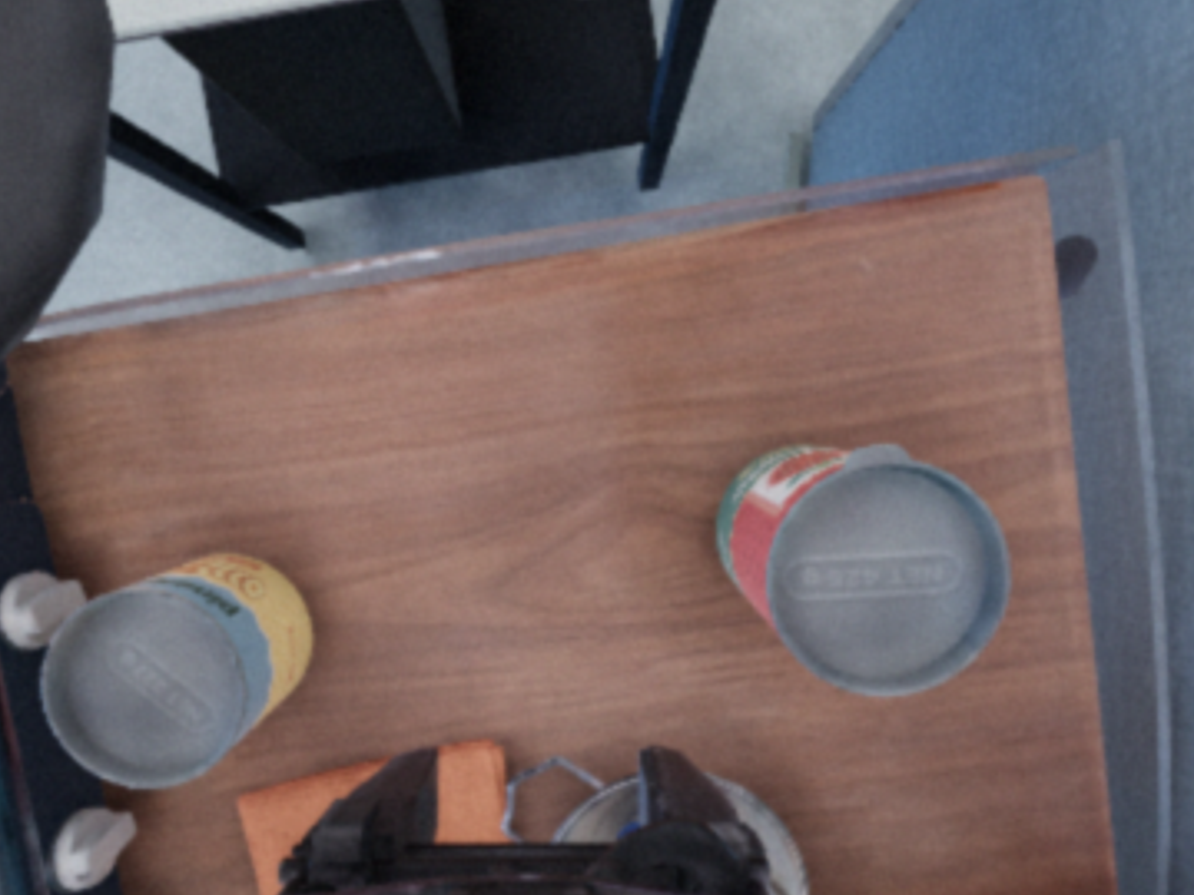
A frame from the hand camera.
Tell me if the tomato can seen at (887, 585) would slide into a 4.7 centimeters opening without touching the sides. Yes or no?
=> No
How long is the tomato can seen at (887, 585), as best you can tell?
=> Roughly 9.0 centimeters
In this picture, how far from the camera is the tomato can seen at (887, 585)?
=> Roughly 20.1 centimeters
